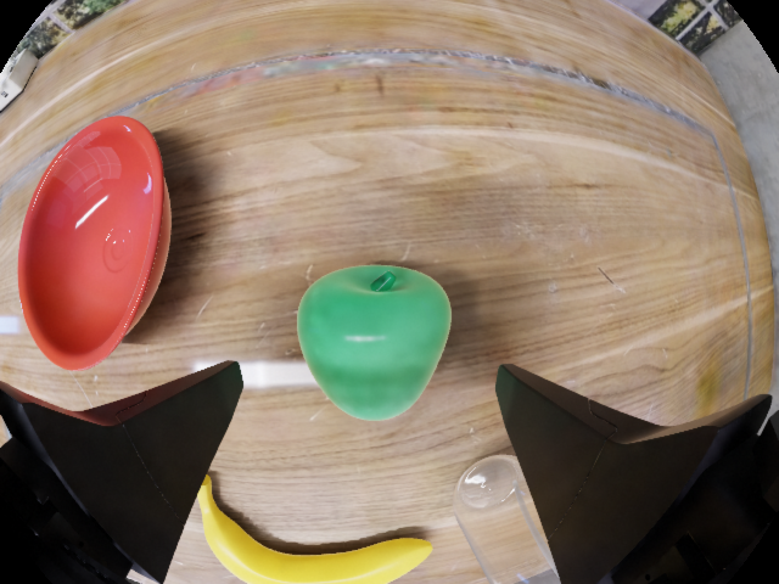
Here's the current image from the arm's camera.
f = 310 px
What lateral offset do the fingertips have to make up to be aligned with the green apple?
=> right 0.4 cm
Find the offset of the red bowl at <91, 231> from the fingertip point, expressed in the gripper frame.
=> left 22.3 cm / up 5.6 cm / forward 7.8 cm
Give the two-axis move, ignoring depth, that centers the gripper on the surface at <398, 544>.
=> right 1.4 cm / down 15.0 cm
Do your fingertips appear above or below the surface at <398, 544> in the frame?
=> above
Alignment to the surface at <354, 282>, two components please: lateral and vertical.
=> left 0.8 cm / up 2.1 cm
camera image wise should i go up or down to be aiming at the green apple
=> up
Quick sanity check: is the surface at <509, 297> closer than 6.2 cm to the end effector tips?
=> no
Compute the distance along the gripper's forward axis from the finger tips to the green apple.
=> approx. 2.1 cm
